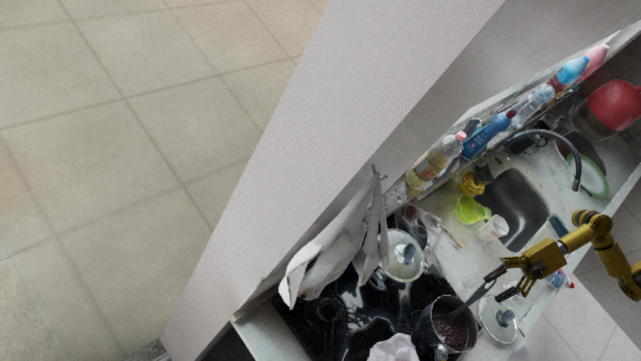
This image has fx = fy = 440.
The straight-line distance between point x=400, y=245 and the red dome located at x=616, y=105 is 5.8 ft.
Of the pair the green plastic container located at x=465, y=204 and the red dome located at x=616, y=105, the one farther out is the red dome.
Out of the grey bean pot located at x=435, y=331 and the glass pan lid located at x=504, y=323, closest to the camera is the grey bean pot.
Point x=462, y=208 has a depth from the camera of 5.8 ft.
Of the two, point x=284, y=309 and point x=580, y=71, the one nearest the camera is point x=284, y=309.
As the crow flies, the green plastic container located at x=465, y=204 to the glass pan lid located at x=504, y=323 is 1.6 ft.
